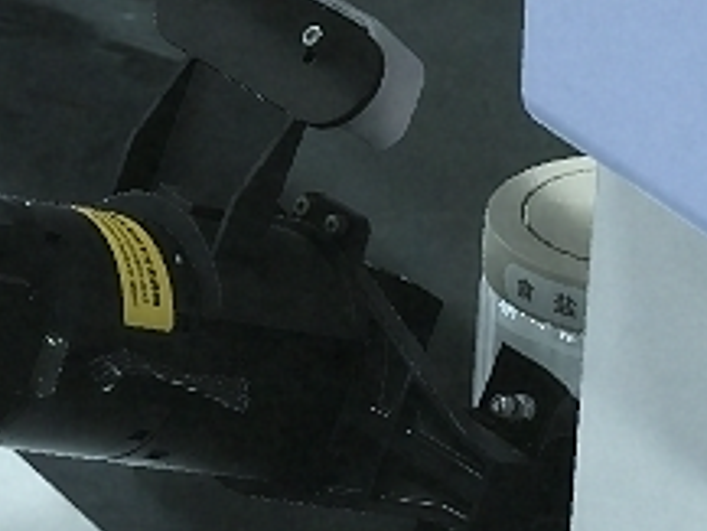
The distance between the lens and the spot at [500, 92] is 1.409 m.
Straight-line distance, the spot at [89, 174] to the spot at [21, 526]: 0.234 m.
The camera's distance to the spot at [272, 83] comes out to 1.036 m.
